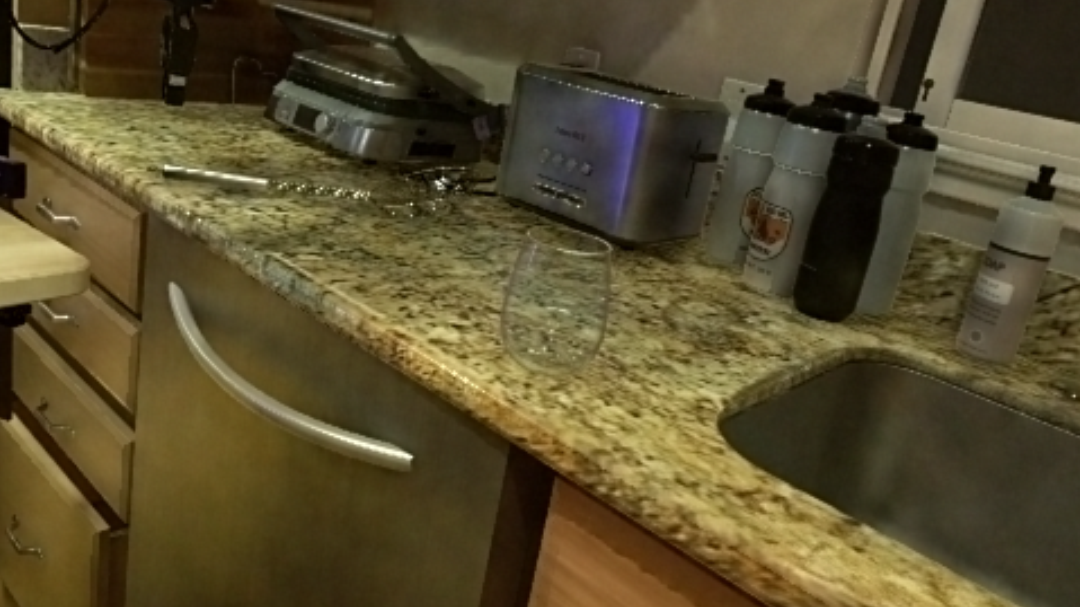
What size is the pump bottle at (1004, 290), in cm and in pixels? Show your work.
True span ≈ 21.2 cm
Edges: (979, 360), (1049, 167)
Span in the image = √((1049 - 979)² + (360 - 167)²) = 205 px
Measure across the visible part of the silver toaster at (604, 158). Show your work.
True span ≈ 28.5 cm
Edges: (505, 134), (712, 184)
Span in the image = √((712 - 505)² + (184 - 134)²) = 213 px
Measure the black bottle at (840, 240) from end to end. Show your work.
True span ≈ 17.7 cm
Edges: (818, 320), (863, 162)
Span in the image = √((863 - 818)² + (320 - 162)²) = 164 px
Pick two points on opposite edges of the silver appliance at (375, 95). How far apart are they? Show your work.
True span ≈ 18.8 cm
Edges: (359, 157), (393, 31)
Span in the image = √((393 - 359)² + (157 - 31)²) = 131 px
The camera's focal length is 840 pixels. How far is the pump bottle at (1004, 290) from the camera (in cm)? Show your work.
Depth = focal length · true span / span in the image = 840 · 21.2 / 205 = 86.9 cm
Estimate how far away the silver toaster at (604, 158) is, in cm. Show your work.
Depth = focal length · true span / span in the image = 840 · 28.5 / 213 = 112.4 cm
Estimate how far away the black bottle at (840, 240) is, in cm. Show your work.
Depth = focal length · true span / span in the image = 840 · 17.7 / 164 = 90.7 cm
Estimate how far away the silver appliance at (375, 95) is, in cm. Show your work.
Depth = focal length · true span / span in the image = 840 · 18.8 / 131 = 120.5 cm
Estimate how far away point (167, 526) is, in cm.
100.6
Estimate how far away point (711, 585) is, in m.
0.533
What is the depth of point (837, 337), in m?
0.891
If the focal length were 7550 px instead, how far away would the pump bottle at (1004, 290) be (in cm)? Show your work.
Depth = focal length · true span / span in the image = 7550 · 21.2 / 205 = 780.8 cm
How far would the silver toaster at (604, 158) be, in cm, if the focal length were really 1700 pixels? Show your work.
Depth = focal length · true span / span in the image = 1700 · 28.5 / 213 = 227.5 cm
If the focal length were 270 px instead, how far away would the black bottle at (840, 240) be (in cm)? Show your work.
Depth = focal length · true span / span in the image = 270 · 17.7 / 164 = 29.1 cm
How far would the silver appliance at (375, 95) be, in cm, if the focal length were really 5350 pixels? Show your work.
Depth = focal length · true span / span in the image = 5350 · 18.8 / 131 = 767.8 cm
